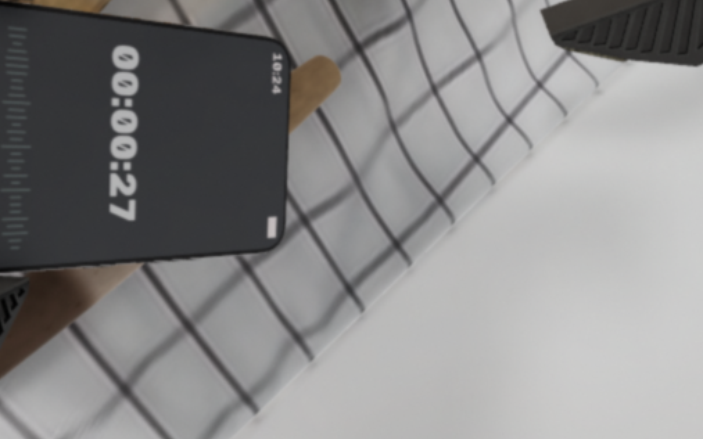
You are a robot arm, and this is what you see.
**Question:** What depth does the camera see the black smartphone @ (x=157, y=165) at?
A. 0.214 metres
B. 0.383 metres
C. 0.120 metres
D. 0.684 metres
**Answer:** A

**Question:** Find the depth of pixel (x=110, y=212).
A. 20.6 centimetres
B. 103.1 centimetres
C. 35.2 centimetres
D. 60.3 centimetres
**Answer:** A

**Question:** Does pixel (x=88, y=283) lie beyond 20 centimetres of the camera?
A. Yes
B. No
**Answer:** A

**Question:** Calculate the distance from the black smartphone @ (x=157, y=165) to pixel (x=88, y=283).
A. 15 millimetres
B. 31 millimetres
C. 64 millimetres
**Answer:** C

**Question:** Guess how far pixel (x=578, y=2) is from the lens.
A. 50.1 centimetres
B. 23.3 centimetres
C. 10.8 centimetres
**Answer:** B

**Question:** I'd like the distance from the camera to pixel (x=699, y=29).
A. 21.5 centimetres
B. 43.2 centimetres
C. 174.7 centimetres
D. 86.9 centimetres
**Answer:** A

